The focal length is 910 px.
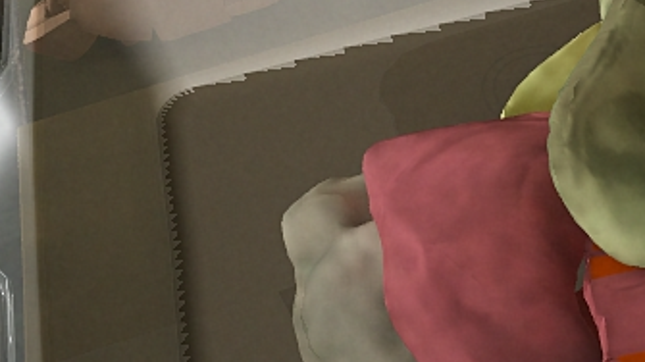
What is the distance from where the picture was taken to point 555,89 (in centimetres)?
31.2

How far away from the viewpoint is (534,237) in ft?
0.84

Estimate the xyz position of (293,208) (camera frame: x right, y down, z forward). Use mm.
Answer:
(-9, 9, 322)

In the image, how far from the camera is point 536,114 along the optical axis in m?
0.29

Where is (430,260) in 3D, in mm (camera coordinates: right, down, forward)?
(30, 22, 254)

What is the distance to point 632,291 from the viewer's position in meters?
0.21

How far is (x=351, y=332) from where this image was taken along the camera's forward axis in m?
0.29

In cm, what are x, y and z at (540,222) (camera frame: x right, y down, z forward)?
(6.2, 1.2, 25.7)

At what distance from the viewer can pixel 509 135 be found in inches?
10.95

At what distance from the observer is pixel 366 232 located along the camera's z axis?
294 mm

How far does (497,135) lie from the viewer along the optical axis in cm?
27.9

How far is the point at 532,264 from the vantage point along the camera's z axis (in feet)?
0.83
